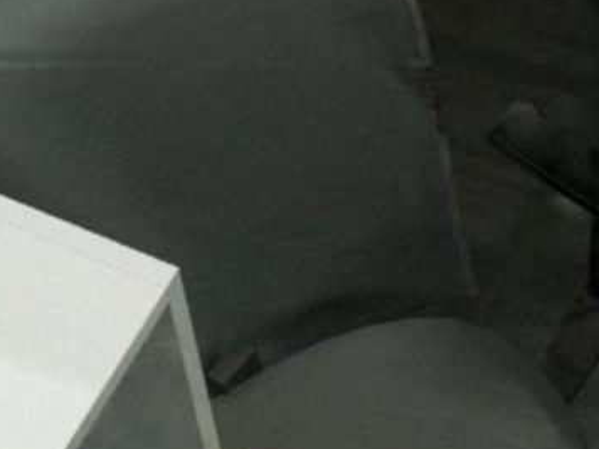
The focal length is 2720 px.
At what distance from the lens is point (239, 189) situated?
244.0 centimetres

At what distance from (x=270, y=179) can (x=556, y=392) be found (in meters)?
0.339

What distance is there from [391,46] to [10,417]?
1.202 m

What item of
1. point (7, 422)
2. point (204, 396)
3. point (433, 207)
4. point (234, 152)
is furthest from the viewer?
point (433, 207)

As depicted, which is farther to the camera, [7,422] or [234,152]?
[234,152]

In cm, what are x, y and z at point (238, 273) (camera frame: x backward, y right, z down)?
(-251.0, -5.7, 4.5)

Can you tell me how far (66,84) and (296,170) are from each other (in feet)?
0.892

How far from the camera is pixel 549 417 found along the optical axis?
250.8cm

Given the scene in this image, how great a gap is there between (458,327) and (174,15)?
469 millimetres

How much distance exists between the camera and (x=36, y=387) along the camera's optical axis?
1230 mm

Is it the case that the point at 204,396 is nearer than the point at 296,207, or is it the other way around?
the point at 204,396

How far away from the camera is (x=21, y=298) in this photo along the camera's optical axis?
1.257 meters

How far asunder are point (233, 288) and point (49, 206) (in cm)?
24.9

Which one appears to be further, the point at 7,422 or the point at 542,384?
the point at 542,384

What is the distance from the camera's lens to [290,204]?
2482 millimetres

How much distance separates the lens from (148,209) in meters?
2.402

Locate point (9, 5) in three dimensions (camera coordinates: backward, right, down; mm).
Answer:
(-2245, -241, -181)

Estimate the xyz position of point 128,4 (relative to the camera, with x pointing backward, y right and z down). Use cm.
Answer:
(-227.3, -14.3, -18.5)

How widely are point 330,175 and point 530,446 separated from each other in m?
0.307

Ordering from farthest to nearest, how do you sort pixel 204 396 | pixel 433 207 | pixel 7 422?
pixel 433 207 > pixel 204 396 > pixel 7 422

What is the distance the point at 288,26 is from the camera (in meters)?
2.330

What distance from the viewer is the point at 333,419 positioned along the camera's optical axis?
2514 millimetres

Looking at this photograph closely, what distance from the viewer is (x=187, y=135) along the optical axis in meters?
2.369
